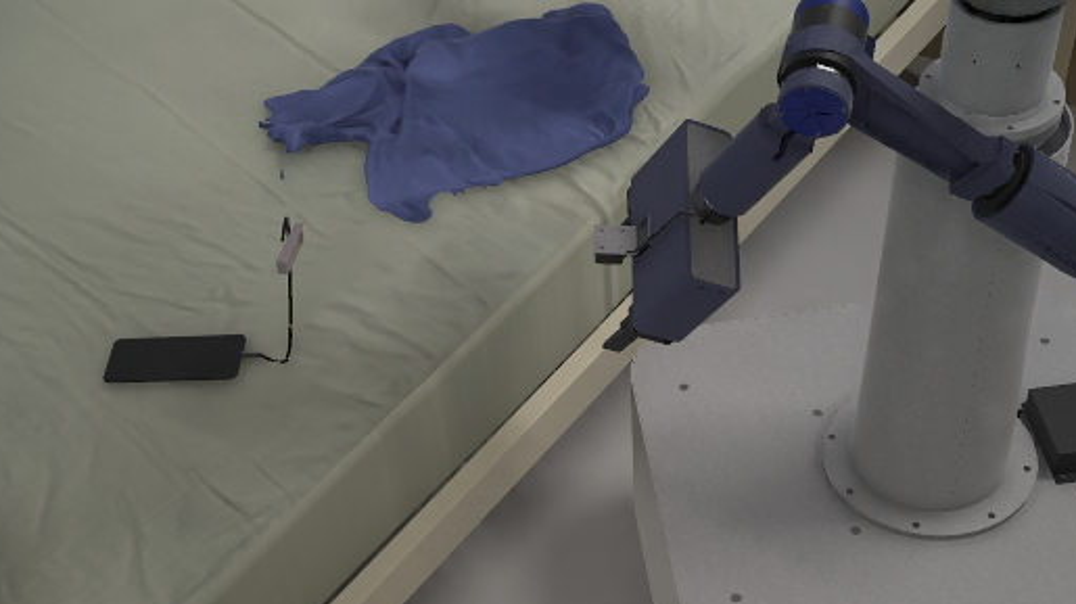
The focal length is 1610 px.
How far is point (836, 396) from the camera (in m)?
1.999
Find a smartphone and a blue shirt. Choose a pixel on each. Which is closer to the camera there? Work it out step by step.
Smartphone: pixel (220, 366), depth ~ 184.9 cm
Blue shirt: pixel (492, 103), depth ~ 214.8 cm
Depths: 184.9 < 214.8
Closer to the camera: smartphone
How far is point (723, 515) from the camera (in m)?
1.885
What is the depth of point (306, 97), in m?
2.181
